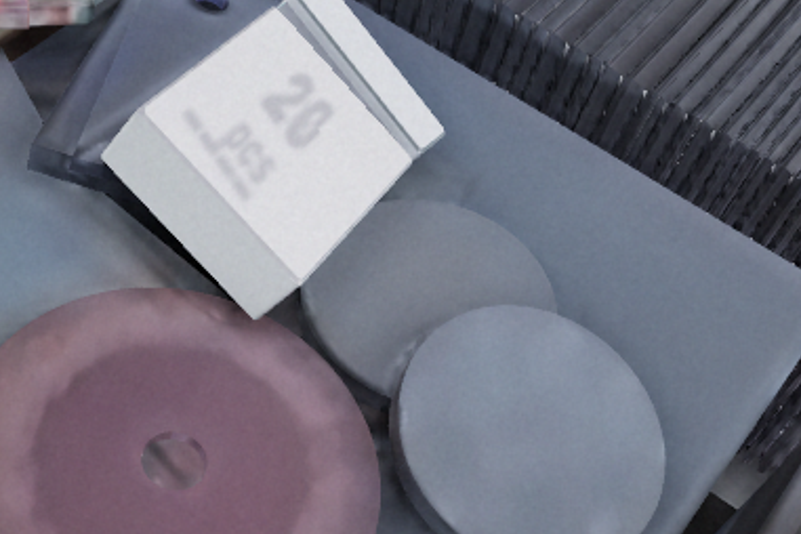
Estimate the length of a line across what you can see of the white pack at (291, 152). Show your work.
Real span ≈ 5.9 cm
Edge pixels: (203, 59), (357, 222)
Apparent span = sqrt((357 - 203)^2 + (222 - 59)^2) = 224 px
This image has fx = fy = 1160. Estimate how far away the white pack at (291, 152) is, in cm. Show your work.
Depth = focal length * real span / apparent span = 1160 * 5.9 / 224 = 30.6 cm
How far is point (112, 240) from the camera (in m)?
0.324
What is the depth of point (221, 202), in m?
0.290
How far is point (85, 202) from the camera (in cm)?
32.8
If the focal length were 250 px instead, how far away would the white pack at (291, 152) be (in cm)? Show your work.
Depth = focal length * real span / apparent span = 250 * 5.9 / 224 = 6.6 cm
